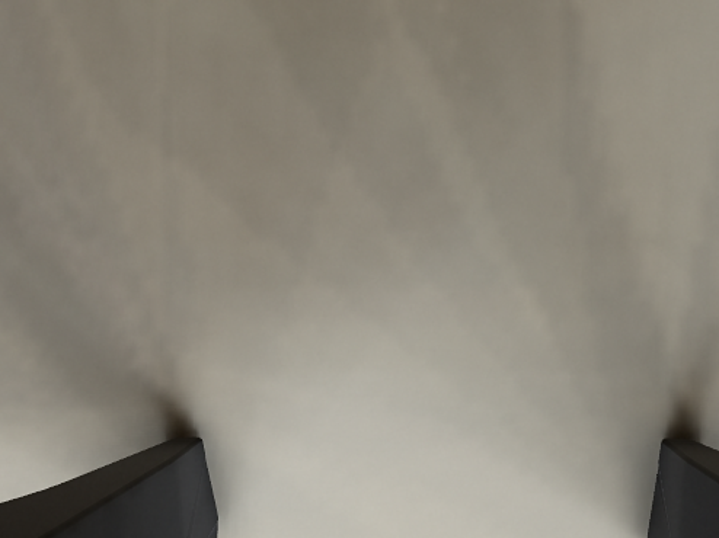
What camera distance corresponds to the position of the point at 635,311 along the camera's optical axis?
11.1cm

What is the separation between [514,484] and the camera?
0.126m

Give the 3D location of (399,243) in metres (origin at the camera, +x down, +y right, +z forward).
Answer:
(-0.003, 0.004, 0.108)

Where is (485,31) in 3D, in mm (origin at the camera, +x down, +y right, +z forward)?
(-21, 11, 95)

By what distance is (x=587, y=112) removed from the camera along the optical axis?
0.098 meters

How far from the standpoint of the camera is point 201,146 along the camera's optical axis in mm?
103

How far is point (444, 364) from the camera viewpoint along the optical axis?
116mm

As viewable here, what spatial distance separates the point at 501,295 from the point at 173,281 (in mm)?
33

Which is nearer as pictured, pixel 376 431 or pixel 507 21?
pixel 507 21

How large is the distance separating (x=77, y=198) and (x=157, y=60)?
17mm

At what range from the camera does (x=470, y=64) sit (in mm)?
97

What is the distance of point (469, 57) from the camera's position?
3.79 inches

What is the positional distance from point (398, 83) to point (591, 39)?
0.018 metres

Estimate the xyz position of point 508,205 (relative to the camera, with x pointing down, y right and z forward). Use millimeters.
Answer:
(-6, 14, 105)

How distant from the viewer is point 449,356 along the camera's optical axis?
0.378ft

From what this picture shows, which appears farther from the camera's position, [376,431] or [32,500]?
[376,431]

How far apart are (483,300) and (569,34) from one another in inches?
1.17

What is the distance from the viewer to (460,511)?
13.0 cm

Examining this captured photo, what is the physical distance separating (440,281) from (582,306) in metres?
0.015
